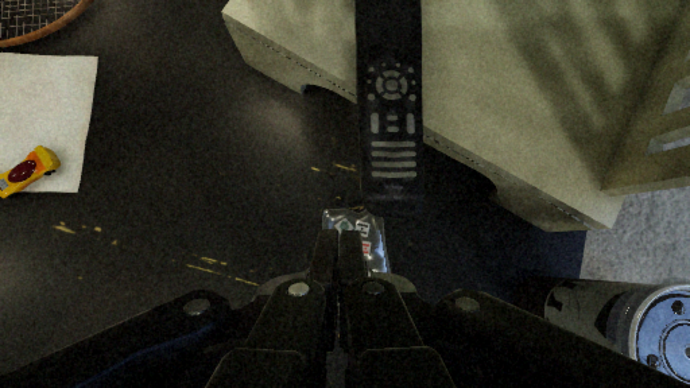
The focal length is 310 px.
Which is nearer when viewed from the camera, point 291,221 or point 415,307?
point 415,307

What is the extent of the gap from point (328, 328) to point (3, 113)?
1.642ft

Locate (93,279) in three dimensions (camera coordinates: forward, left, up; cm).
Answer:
(33.8, 27.6, -9.4)

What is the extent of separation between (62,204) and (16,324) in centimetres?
13.3

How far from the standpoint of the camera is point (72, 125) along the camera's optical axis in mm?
359

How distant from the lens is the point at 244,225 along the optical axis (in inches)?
13.88

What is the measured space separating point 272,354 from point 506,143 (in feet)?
0.985

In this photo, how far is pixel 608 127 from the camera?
29.3 centimetres

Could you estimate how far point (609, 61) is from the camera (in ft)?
0.993

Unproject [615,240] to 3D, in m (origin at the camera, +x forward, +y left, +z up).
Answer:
(0.767, -0.674, -0.116)

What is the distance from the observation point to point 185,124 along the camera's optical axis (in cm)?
36.7

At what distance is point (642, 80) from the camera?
0.301 meters

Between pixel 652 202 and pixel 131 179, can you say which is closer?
pixel 131 179

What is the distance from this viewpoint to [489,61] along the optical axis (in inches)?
11.71

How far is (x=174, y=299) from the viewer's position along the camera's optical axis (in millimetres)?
63

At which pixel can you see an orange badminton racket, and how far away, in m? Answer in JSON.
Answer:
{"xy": [33, 37], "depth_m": 0.365}

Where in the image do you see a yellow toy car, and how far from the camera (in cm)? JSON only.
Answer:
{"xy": [43, 166], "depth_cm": 33.6}

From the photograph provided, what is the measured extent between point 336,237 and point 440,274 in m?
0.287

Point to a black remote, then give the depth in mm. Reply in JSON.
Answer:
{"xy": [386, 74], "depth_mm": 262}

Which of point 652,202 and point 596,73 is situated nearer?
point 596,73
